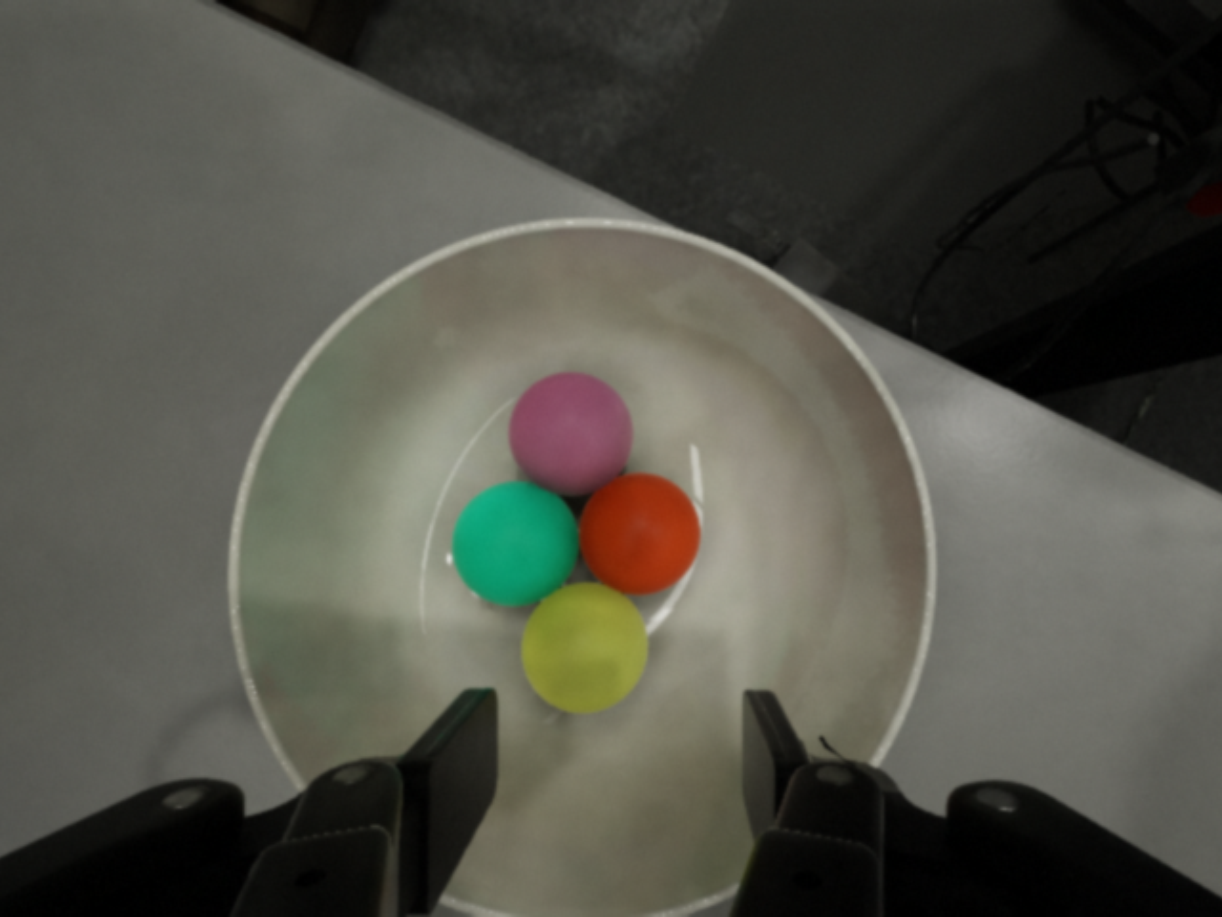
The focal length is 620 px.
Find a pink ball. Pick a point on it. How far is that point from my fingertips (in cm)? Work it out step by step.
Where the fingertips would meet: pixel (620, 732), depth ≈ 13.0 cm
Pink ball: pixel (566, 419), depth ≈ 17.9 cm
Ahead = object depth − fingertip depth = 17.9 − 13.0 = 4.9 cm
Right of the fingertips ≈ -1.9 cm
Down from the fingertips ≈ -6.9 cm
Total distance = √(ahead² + right² + down²) = √(4.9² + (-1.9)² + (-6.9)²) = 8.7 cm
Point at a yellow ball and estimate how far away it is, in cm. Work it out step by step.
Location: (598, 671)
Opposite edges: (584, 583), (584, 712)
Size in pixels = 712 − 583 = 129 px
Physical size ≈ 3.8 cm
Distance from the camera = focal length × physical size / size in pixels = 620 × 3.8 / 129 = 18.3 cm
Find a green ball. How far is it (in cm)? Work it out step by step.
Location: (493, 532)
Opposite edges: (452, 543), (578, 543)
Size in pixels = 578 − 452 = 126 px
Physical size ≈ 3.8 cm
Distance from the camera = focal length × physical size / size in pixels = 620 × 3.8 / 126 = 18.7 cm
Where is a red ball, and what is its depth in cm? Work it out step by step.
Location: (627, 530)
Opposite edges: (596, 576), (683, 490)
Size in pixels = √((683 − 596)² + (576 − 490)²) = 122 px
Physical size ≈ 3.8 cm
Distance from the camera = focal length × physical size / size in pixels = 620 × 3.8 / 122 = 19.3 cm
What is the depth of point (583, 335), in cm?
20.2
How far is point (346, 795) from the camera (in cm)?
7.7
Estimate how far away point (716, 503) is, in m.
0.219
